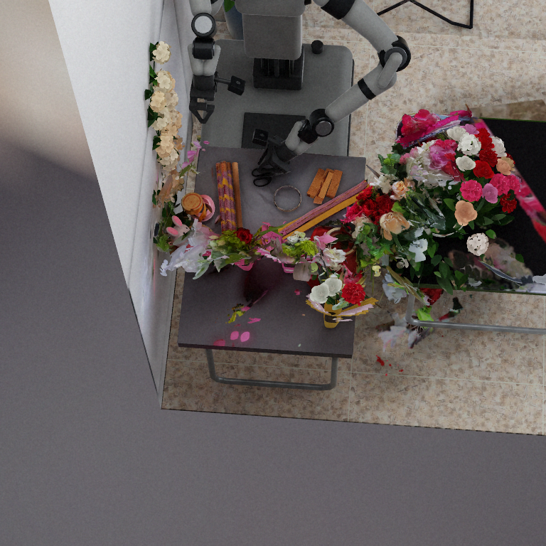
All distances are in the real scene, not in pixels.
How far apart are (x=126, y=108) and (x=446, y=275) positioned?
3.752 feet

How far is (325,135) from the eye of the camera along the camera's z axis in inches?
170.72

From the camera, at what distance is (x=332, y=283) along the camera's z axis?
4169 mm

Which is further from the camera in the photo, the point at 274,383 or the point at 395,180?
the point at 274,383

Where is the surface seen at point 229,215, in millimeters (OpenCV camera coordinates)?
(-127, -166, 4446)

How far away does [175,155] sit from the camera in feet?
13.89

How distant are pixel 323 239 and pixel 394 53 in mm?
547

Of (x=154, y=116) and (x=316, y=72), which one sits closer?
(x=154, y=116)

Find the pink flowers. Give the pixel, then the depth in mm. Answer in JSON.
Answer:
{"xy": [424, 120], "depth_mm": 4559}

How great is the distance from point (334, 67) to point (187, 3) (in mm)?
553

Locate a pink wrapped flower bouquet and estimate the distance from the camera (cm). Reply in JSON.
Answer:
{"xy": [240, 253], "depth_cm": 419.2}

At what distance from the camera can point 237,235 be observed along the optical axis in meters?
4.28

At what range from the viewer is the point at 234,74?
5.00 metres

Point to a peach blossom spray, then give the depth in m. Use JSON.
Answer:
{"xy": [165, 114], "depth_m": 4.018}

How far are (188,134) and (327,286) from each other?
1119 mm

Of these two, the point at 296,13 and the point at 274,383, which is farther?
the point at 274,383

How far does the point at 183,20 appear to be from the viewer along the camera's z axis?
4683mm

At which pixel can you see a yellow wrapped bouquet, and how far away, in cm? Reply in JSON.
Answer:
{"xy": [349, 293], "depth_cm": 414.6}

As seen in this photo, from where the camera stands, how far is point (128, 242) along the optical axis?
150.22 inches

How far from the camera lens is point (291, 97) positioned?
4.97m

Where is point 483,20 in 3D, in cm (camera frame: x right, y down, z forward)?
(72.6, -87.1, 529.9)
